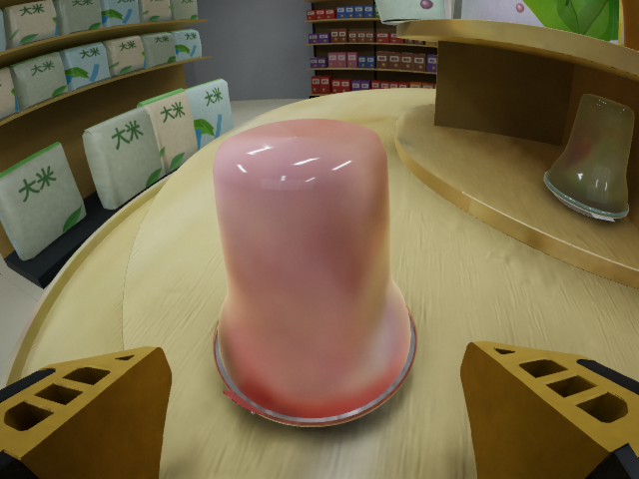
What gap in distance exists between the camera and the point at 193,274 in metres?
0.197

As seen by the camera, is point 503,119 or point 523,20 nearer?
point 523,20

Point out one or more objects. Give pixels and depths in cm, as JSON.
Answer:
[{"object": "pink jelly cup", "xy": [321, 316], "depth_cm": 9.1}, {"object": "green jelly cup", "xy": [612, 125], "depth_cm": 16.6}]

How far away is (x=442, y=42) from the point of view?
34.8 cm

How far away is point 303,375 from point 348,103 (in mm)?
622

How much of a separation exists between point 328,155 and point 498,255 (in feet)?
0.567

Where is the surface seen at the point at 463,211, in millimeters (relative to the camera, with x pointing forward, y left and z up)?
(248, -117, 23)

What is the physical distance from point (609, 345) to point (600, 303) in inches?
1.39

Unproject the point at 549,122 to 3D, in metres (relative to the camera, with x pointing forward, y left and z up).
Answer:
(0.352, -0.315, 0.161)

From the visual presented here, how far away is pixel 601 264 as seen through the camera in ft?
0.543

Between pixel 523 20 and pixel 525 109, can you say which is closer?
pixel 523 20

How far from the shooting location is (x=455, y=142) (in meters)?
0.353

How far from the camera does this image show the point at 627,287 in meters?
0.156

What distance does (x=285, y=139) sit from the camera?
8.9 cm

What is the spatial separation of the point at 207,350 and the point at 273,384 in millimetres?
63

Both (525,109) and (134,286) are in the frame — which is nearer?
(134,286)

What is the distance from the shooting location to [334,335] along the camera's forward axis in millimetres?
95

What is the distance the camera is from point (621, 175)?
0.180m
